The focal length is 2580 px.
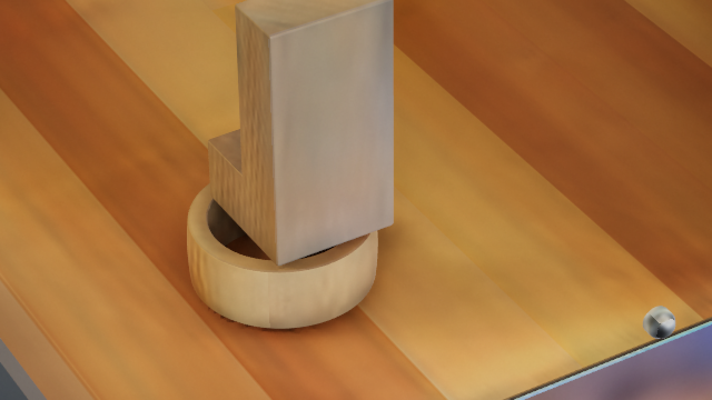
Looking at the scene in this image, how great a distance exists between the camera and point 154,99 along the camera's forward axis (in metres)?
0.608

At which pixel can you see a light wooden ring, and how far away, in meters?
[309, 295], 0.532 meters

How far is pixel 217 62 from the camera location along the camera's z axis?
621 mm

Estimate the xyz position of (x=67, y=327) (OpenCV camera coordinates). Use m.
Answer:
(-0.060, 0.027, 0.538)

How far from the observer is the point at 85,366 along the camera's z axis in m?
0.528

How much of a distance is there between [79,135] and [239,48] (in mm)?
97

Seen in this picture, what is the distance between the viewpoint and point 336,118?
0.515 metres

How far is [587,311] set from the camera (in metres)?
0.541

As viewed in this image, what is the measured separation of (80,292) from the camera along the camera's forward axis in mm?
548

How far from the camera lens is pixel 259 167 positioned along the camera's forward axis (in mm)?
520

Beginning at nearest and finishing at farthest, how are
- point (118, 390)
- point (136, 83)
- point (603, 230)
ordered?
1. point (118, 390)
2. point (603, 230)
3. point (136, 83)

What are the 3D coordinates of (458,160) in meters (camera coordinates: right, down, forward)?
(0.023, -0.009, 0.587)

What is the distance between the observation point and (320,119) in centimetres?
51.3

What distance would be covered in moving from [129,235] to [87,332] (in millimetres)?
35

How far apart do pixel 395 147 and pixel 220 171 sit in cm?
6.4

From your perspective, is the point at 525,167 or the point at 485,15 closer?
the point at 525,167

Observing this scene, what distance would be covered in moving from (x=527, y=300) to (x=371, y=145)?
51mm

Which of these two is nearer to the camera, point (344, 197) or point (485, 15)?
point (344, 197)
